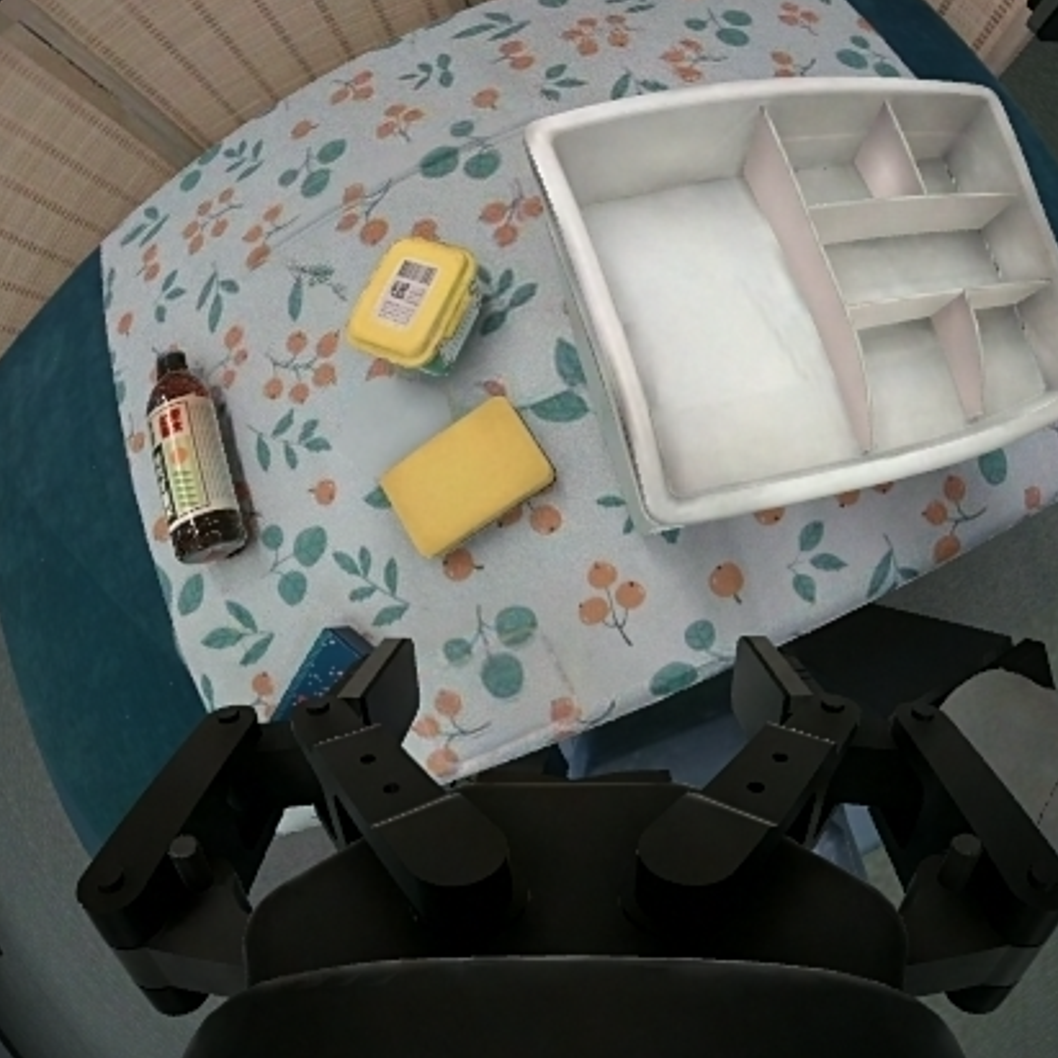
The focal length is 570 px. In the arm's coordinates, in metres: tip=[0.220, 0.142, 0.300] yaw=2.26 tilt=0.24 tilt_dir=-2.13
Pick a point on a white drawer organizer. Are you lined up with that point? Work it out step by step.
White drawer organizer: pixel (871, 271)
Going straight down, the gripper lands at: (604, 591)
Gap right in the picture ~ 0.125 m
Gap up in the picture ~ 0.153 m
Picture right, in the arm's axes = (cos(yaw), sin(yaw)) = (cos(2.26), sin(2.26)) = (-0.636, 0.772)
Picture up, in the arm's axes = (-sin(yaw), cos(yaw)) = (-0.772, -0.636)
Move = gap right * picture right + gap up * picture up = 0.125 * (-0.636, 0.772) + 0.153 * (-0.772, -0.636) = (-0.198, -0.001) m
New position = tip + move = (0.220, 0.142) + (-0.198, -0.001) = (0.022, 0.141) m
Distance to move = sqrt((-0.198)**2 + (-0.001)**2) = 0.198 m
Lined up (within 0.02 m)? 0.198 >= 0.02, so no
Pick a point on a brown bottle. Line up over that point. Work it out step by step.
Brown bottle: pixel (176, 446)
Going straight down, the gripper lands at: (604, 591)
Gap right in the picture ~ -0.337 m
Gap up in the picture ~ 0.121 m
Picture right, in the arm's axes = (cos(yaw), sin(yaw)) = (cos(2.26), sin(2.26)) = (-0.636, 0.772)
Picture up, in the arm's axes = (-sin(yaw), cos(yaw)) = (-0.772, -0.636)
Move = gap right * picture right + gap up * picture up = -0.337 * (-0.636, 0.772) + 0.121 * (-0.772, -0.636) = (0.121, -0.337) m
New position = tip + move = (0.220, 0.142) + (0.121, -0.337) = (0.341, -0.195) m
Distance to move = sqrt(0.121**2 + (-0.337)**2) = 0.358 m
Lined up already (within 0.02 m)? 0.358 >= 0.02, so no
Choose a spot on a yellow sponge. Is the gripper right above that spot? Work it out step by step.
Yellow sponge: pixel (462, 467)
Going straight down, the gripper lands at: (604, 591)
Gap right in the picture ~ -0.097 m
Gap up in the picture ~ 0.088 m
Picture right, in the arm's axes = (cos(yaw), sin(yaw)) = (cos(2.26), sin(2.26)) = (-0.636, 0.772)
Picture up, in the arm's axes = (-sin(yaw), cos(yaw)) = (-0.772, -0.636)
Move = gap right * picture right + gap up * picture up = -0.097 * (-0.636, 0.772) + 0.088 * (-0.772, -0.636) = (-0.006, -0.131) m
New position = tip + move = (0.220, 0.142) + (-0.006, -0.131) = (0.214, 0.011) m
Distance to move = sqrt((-0.006)**2 + (-0.131)**2) = 0.131 m
Lined up (within 0.02 m)? 0.131 >= 0.02, so no
